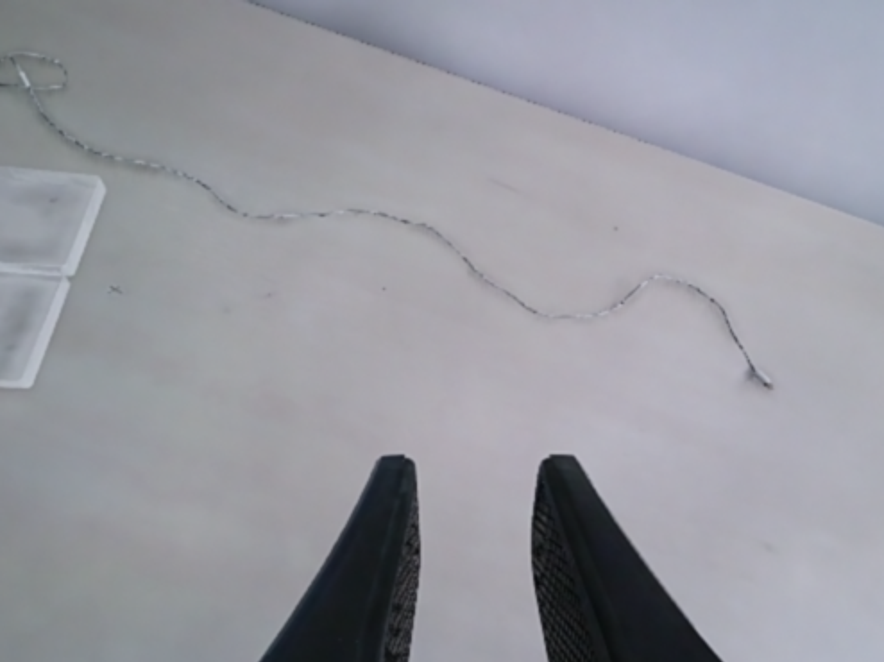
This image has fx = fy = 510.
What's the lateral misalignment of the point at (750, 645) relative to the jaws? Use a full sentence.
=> With respect to the gripper tips, the lateral displacement of the point at (750, 645) is 7.6in right.
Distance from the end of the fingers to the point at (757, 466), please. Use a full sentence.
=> The straight-line distance between the gripper tips and the point at (757, 466) is 15.7in.
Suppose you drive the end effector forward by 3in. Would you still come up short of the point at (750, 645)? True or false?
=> True.
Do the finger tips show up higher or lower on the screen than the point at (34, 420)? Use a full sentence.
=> In the picture, the finger tips appear lower than the point at (34, 420).
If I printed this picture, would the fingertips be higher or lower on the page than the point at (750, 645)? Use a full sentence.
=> The fingertips are higher in the picture.
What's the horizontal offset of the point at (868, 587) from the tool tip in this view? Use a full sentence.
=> The lateral shift required before the jaws line up with the point at (868, 587) is 11.8in right.
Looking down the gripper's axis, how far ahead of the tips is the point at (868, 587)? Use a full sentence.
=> Measured along the approach axis, the fingertips are short of the point at (868, 587) by 6.0in.
